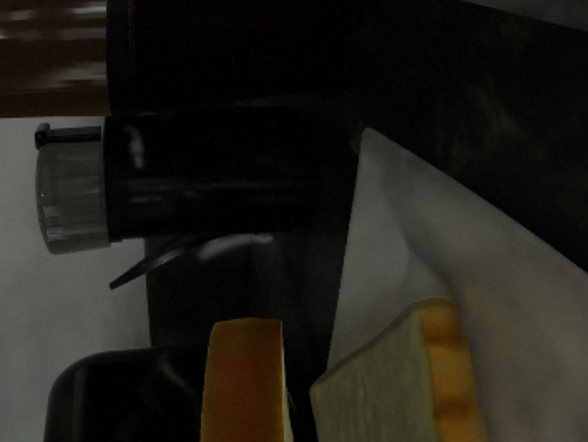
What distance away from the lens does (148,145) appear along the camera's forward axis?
0.302 meters

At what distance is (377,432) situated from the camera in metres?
0.185

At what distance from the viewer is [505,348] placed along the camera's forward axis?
0.145 m

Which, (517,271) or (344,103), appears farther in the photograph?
(344,103)

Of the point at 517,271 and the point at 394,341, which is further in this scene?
the point at 394,341

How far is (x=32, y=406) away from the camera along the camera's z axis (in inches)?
19.16

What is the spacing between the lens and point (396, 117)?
0.737ft

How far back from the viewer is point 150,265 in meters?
0.354

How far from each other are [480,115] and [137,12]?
163 millimetres

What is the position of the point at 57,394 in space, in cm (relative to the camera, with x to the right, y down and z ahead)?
(-16.2, 11.5, 31.6)

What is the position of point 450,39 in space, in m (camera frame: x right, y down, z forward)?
(0.058, -0.068, 0.181)

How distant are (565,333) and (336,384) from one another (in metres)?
0.127

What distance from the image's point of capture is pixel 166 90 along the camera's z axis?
26.3 centimetres

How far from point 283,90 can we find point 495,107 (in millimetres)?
162

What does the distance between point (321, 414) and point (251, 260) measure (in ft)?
0.934

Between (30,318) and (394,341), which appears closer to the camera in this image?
(394,341)

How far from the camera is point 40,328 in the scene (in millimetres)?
478
